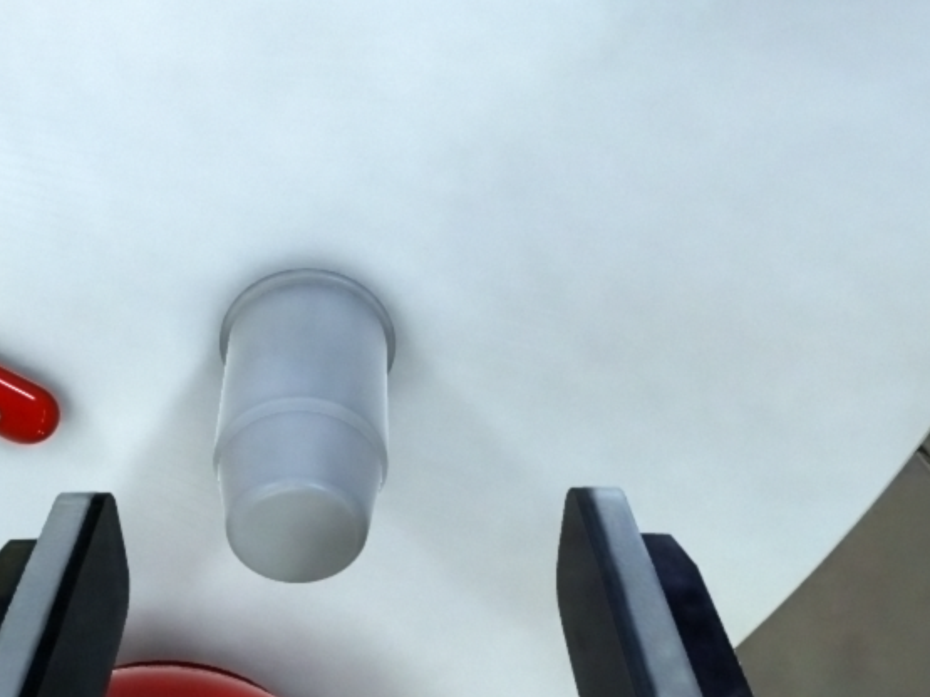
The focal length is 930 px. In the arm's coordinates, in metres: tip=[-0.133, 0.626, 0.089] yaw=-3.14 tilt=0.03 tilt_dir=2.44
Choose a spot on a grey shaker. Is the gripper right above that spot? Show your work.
Grey shaker: at (315, 485)
Where the gripper would land: (346, 185)
Gap right in the image ≈ -0.007 m
Gap up in the image ≈ -0.032 m
Image right, in the arm's axes = (cos(yaw), sin(yaw)) = (cos(-3.14), sin(-3.14)) = (-1.000, -0.002)
Image up, in the arm's axes = (-sin(yaw), cos(yaw)) = (0.002, -1.000)
Move = gap right · image right + gap up · image up = -0.007 · (-1.000, -0.002) + (-0.032) · (0.002, -1.000) = (0.007, 0.032) m
New position = tip + move = (-0.133, 0.626) + (0.007, 0.032) = (-0.126, 0.658) m
Length of the move = √(0.007² + 0.032²) = 0.033 m
Lined up (within 0.02 m)? 0.033 ≥ 0.02, so no
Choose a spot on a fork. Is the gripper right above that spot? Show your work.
Fork: at (15, 413)
Where the gripper would land: (346, 185)
Gap right in the image ≈ -0.087 m
Gap up in the image ≈ -0.059 m
Image right, in the arm's axes = (cos(yaw), sin(yaw)) = (cos(-3.14), sin(-3.14)) = (-1.000, -0.002)
Image up, in the arm's axes = (-sin(yaw), cos(yaw)) = (0.002, -1.000)
Move = gap right · image right + gap up · image up = -0.087 · (-1.000, -0.002) + (-0.059) · (0.002, -1.000) = (0.087, 0.059) m
New position = tip + move = (-0.133, 0.626) + (0.087, 0.059) = (-0.046, 0.685) m
Length of the move = √(0.087² + 0.059²) = 0.105 m
Lined up (within 0.02 m)? 0.105 ≥ 0.02, so no
